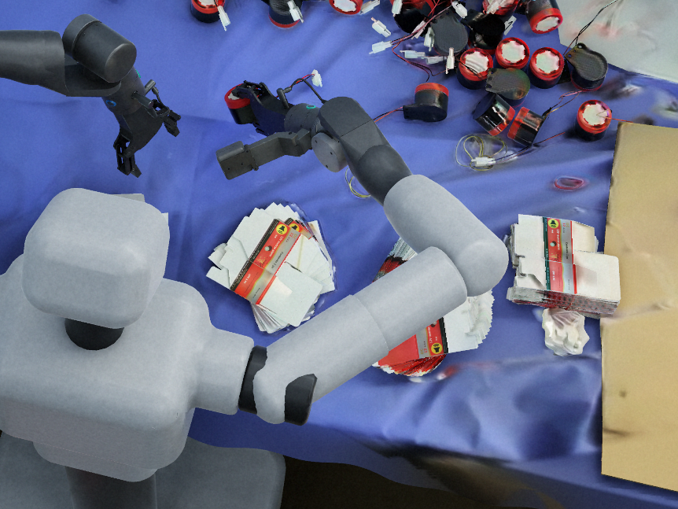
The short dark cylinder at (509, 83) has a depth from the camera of 3.1 metres.
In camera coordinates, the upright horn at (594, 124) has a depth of 3.1 metres.
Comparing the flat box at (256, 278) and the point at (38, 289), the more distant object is the flat box at (256, 278).
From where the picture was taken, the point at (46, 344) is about 2.4 metres away.
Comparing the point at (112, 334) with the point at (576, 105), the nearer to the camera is the point at (112, 334).
